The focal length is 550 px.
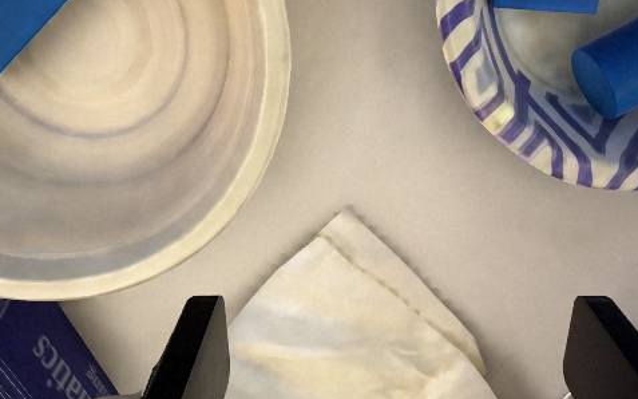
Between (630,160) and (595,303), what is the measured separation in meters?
0.11

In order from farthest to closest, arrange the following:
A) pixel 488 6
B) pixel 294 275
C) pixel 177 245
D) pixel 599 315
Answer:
pixel 294 275, pixel 488 6, pixel 177 245, pixel 599 315

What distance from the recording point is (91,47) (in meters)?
0.20

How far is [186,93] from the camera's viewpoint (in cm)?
20.8

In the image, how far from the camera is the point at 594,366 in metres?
0.10

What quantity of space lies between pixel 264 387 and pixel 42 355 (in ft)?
0.30

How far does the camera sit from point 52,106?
0.21 m

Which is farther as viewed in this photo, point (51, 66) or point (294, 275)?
point (294, 275)

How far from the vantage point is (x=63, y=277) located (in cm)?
17.8

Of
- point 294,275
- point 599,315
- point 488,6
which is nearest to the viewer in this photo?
point 599,315

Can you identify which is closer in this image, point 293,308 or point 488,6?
point 488,6

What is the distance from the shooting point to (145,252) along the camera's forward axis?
178 millimetres

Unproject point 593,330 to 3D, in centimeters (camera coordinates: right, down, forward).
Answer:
(5.3, 2.5, 10.6)

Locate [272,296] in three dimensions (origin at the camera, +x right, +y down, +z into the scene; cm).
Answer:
(-2.0, 4.2, 24.4)

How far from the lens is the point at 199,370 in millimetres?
98

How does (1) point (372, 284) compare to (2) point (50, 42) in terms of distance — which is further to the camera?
(1) point (372, 284)

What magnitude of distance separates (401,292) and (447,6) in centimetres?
12.6

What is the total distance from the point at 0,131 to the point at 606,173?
0.22 m

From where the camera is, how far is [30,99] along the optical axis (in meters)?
0.21

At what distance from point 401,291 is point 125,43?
15.1 cm

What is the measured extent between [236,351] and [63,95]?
0.409 feet

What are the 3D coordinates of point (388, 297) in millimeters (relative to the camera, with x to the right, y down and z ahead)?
(31, 43, 244)

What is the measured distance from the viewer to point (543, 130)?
0.19m
